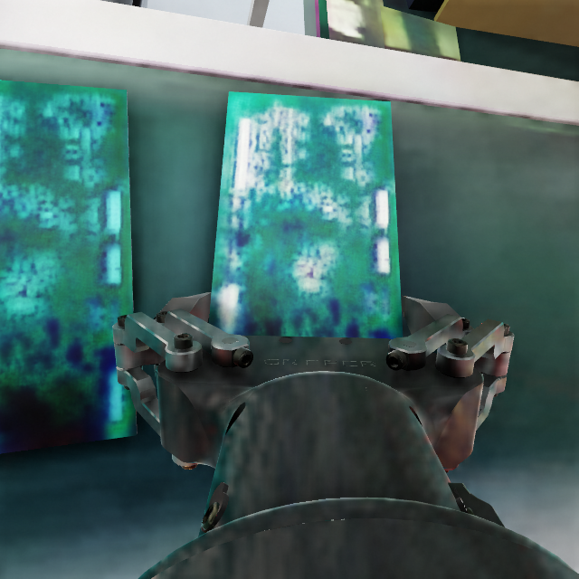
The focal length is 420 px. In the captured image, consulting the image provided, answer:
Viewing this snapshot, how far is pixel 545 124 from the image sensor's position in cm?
33.7

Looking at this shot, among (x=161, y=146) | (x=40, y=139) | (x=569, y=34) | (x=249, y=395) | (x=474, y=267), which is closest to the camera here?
(x=249, y=395)

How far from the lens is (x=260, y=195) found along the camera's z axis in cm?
23.5

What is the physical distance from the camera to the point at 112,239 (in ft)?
0.699

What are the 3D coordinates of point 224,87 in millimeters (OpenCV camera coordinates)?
(-41, -128, 269)

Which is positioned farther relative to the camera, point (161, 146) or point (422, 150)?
point (422, 150)

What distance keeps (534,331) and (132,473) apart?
259 mm

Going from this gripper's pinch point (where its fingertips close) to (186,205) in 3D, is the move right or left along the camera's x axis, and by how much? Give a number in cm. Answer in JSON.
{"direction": "left", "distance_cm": 6.8}

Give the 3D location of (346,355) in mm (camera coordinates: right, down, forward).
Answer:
(18, 20, 130)

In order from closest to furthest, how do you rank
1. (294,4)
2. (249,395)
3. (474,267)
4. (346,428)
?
(346,428) → (249,395) → (474,267) → (294,4)

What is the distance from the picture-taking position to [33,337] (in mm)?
193

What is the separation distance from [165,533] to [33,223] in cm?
16.1

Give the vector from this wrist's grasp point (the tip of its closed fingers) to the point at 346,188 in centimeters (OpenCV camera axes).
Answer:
(2.3, -6.0, 0.4)

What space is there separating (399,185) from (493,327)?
0.168 metres

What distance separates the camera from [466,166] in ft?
0.999

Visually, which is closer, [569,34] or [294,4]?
[569,34]

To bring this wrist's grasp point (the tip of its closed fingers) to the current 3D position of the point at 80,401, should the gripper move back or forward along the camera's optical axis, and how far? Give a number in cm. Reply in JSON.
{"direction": "back", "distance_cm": 4.4}

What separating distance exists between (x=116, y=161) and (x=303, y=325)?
0.131 m

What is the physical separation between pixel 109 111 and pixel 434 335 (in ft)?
0.675

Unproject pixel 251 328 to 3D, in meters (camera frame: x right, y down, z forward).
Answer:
(-0.019, 0.020, 0.213)

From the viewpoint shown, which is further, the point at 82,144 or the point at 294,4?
the point at 294,4

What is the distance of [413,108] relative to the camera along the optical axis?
305 millimetres

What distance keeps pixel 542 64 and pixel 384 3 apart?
6.07 inches

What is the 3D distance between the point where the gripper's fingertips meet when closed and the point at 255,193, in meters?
0.063

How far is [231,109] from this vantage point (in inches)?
9.89

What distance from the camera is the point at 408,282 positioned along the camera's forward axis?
26.7 centimetres

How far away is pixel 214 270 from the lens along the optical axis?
22.1 centimetres
